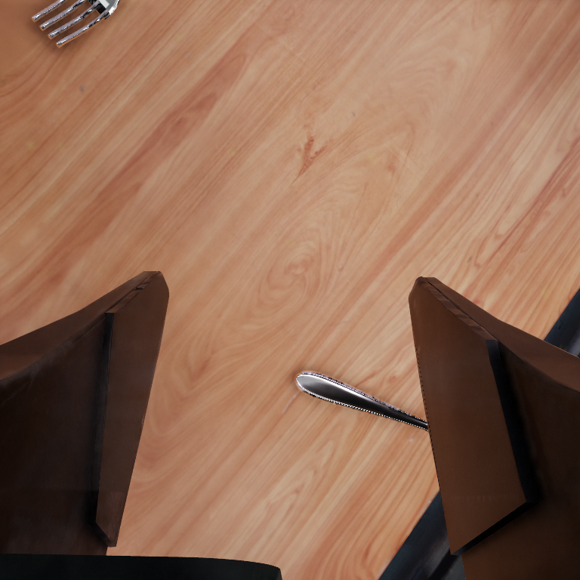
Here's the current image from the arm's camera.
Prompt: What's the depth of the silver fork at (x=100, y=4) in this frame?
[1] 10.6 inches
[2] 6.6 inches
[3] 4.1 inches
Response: [1] 10.6 inches

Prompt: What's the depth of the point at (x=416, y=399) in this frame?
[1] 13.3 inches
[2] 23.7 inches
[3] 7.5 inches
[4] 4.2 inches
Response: [1] 13.3 inches

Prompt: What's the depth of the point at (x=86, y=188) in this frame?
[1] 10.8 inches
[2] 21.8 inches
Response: [1] 10.8 inches

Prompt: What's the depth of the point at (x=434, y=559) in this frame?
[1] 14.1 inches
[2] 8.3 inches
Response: [1] 14.1 inches

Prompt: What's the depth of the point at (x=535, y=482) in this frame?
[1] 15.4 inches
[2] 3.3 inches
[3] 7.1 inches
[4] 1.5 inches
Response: [2] 3.3 inches

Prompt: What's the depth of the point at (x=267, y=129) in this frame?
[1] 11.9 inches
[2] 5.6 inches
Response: [1] 11.9 inches

